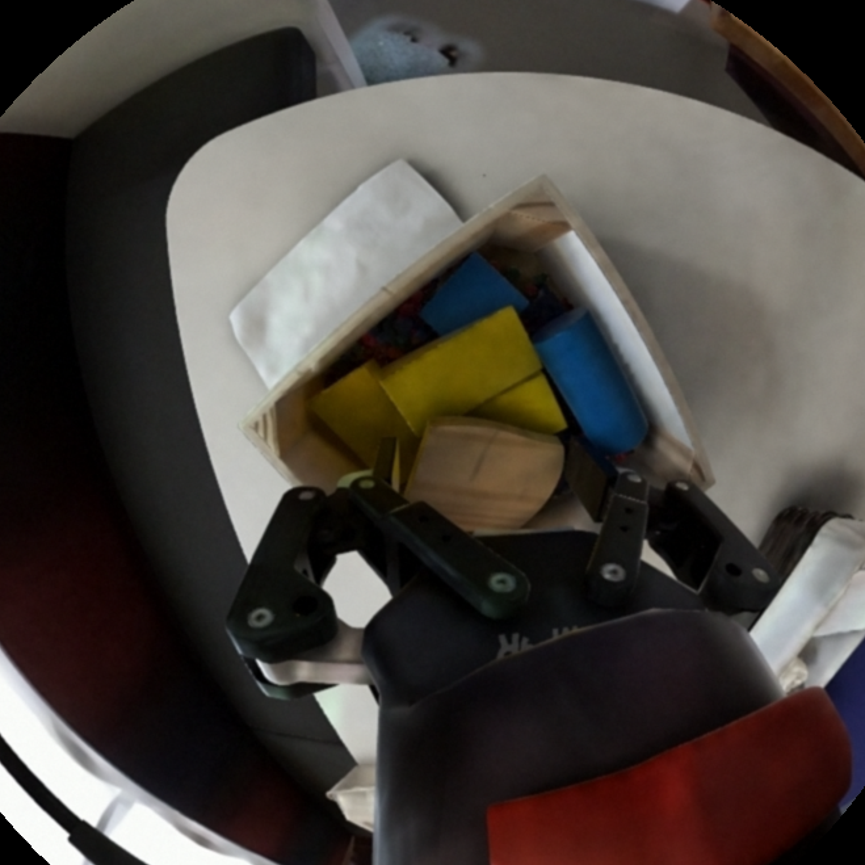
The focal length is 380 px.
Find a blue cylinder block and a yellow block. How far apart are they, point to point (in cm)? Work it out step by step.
Blue cylinder block: at (587, 345), depth ≈ 12.8 cm
Yellow block: at (408, 382), depth ≈ 14.5 cm
Gap across the image ≈ 6.9 cm
Depth gap = 14.5 − 12.8 = 1.7 cm
Total distance = √(gap across the image² + depth gap²) = √(6.9² + 1.7²) = 7.1 cm
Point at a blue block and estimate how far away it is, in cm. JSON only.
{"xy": [467, 284], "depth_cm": 13.5}
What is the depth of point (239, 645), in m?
0.065
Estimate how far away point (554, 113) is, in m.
0.119
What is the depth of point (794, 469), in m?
0.175
